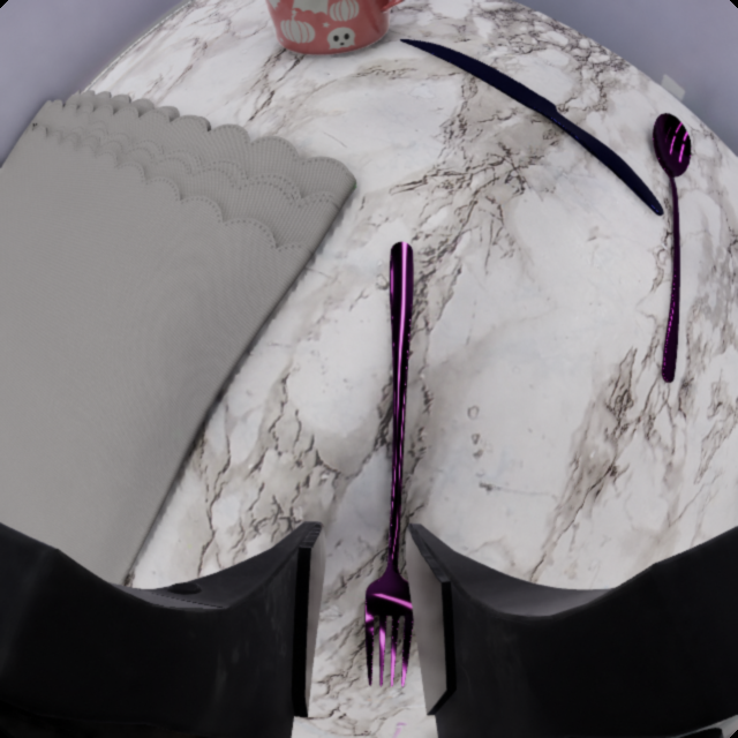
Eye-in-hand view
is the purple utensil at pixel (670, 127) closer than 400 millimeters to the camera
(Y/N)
Y

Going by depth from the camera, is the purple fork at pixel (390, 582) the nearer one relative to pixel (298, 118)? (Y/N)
Y

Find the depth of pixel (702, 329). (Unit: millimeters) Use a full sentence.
In camera coordinates, pixel (702, 329) has a depth of 155 millimeters.

